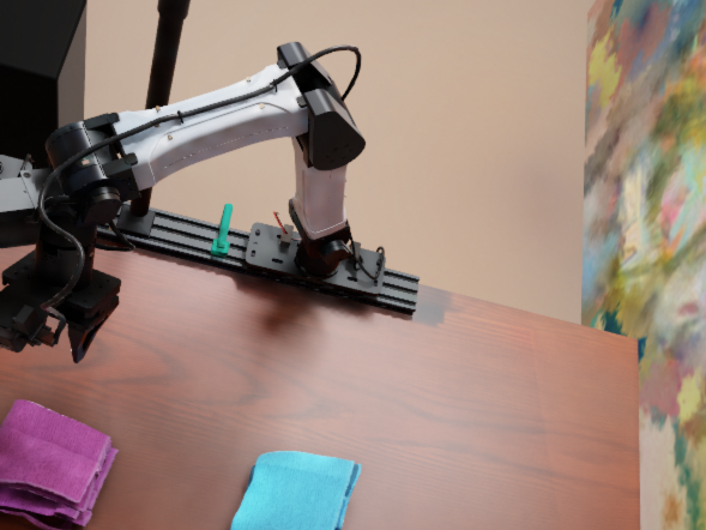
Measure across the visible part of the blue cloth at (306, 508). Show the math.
Physical size ~ 12.7 cm
Endpoints: (243, 499), (345, 515)
Size in the image = sqrt((345 - 243)**2 + (515 - 499)**2) = 103 px
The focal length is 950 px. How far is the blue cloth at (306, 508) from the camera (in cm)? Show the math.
Depth = focal length * physical size / size in the image = 950 * 12.7 / 103 = 117.1 cm
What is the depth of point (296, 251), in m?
1.374
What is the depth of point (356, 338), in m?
1.393
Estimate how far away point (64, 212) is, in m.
0.915
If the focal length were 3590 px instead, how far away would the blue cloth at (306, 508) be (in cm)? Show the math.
Depth = focal length * physical size / size in the image = 3590 * 12.7 / 103 = 442.7 cm
